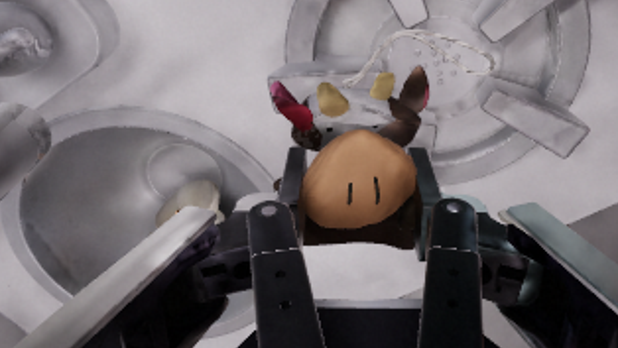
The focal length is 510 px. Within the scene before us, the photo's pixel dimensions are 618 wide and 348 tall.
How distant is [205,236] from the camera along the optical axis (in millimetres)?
132

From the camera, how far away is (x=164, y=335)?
12.7cm

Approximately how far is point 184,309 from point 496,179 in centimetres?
17.6

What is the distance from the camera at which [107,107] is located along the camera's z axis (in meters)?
0.253

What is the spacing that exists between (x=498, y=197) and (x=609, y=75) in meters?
0.080

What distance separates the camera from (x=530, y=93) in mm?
217

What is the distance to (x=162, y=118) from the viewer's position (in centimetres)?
25.3

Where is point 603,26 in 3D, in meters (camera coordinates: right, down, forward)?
(0.128, -0.064, 0.209)

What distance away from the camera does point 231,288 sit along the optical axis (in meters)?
0.140

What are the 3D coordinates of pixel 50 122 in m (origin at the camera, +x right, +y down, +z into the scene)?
(-0.127, -0.026, 0.260)

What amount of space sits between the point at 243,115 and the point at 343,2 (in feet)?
0.246

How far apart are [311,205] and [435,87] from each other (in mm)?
95

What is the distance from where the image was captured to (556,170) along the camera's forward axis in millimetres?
251

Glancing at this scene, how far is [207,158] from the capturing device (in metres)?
0.341

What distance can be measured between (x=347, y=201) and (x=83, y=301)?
7.3cm

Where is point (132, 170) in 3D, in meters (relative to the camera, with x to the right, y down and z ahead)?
(-0.115, -0.004, 0.346)

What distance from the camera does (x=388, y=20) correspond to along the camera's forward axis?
205 millimetres
